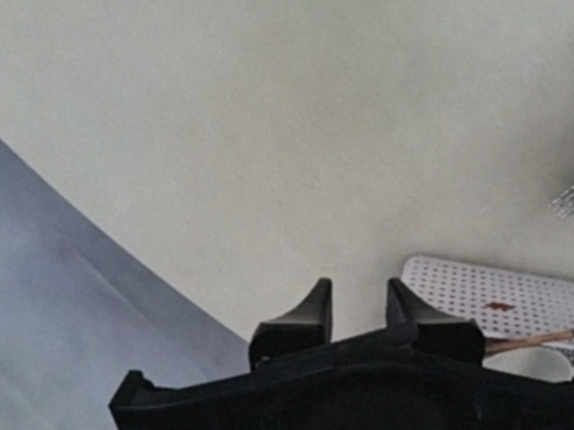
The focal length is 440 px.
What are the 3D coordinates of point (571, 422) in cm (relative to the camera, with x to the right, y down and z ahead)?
(9.0, 6.8, 11.1)

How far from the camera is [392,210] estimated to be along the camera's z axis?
386 mm

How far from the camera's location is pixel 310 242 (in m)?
0.44

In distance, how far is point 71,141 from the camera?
0.46 m

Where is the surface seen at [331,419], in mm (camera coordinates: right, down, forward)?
(10, 49, 98)

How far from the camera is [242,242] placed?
468 millimetres

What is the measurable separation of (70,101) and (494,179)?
0.42 metres

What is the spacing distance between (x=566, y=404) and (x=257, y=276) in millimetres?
400

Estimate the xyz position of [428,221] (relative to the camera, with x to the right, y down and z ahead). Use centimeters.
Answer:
(12.5, 0.6, 38.1)

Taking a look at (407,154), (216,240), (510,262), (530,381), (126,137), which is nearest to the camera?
(530,381)

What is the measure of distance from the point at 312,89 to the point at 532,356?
1.143 ft

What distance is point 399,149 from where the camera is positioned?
13.64 inches

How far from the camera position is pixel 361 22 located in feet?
0.96

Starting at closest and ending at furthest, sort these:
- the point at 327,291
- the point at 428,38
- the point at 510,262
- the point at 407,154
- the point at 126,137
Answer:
the point at 327,291
the point at 428,38
the point at 407,154
the point at 510,262
the point at 126,137

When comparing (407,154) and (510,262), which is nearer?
(407,154)

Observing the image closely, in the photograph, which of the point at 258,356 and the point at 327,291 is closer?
the point at 258,356

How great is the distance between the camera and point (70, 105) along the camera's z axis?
424 mm

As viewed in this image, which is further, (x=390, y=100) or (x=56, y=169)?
(x=56, y=169)

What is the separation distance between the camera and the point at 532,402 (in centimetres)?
11.5

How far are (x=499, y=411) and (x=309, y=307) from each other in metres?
0.08

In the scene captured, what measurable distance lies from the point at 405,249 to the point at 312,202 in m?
0.10

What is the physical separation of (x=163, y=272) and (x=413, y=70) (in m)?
0.39

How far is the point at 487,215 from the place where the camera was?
0.36 meters
